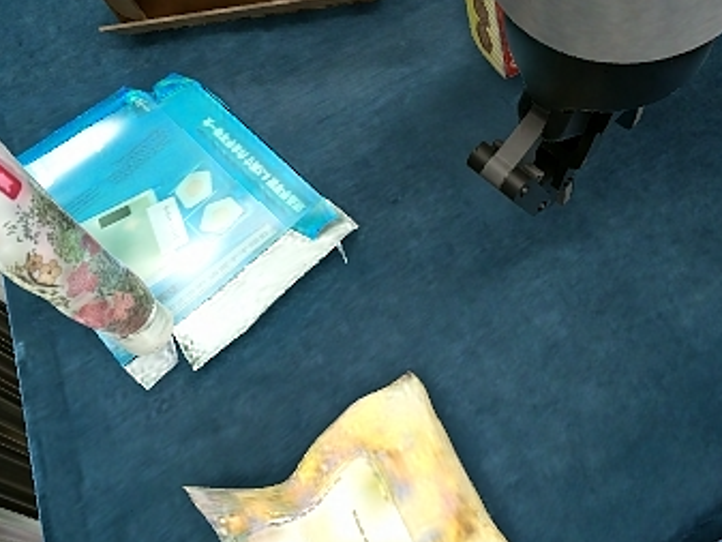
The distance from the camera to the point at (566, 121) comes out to 27.4 centimetres.
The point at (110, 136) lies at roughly 55.6 centimetres from the camera.
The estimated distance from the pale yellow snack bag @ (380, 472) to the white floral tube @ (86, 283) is 17.6 centimetres.
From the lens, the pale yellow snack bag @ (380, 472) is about 37.0 centimetres away.
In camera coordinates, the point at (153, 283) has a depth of 48.7 centimetres.
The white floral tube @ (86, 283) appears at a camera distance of 39.8 centimetres.
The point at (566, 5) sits 19.3 centimetres from the camera.
